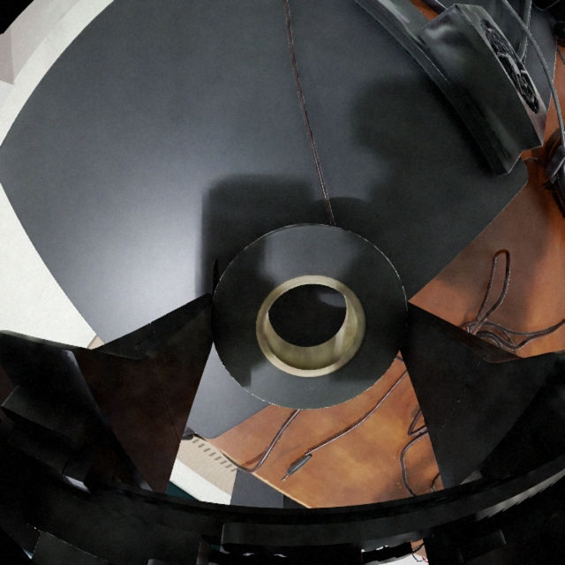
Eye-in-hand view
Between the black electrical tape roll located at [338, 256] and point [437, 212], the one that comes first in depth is the black electrical tape roll located at [338, 256].
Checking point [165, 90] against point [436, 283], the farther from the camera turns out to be point [436, 283].
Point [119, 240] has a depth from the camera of 13.3 cm.
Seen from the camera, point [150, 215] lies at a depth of 13.0 cm.
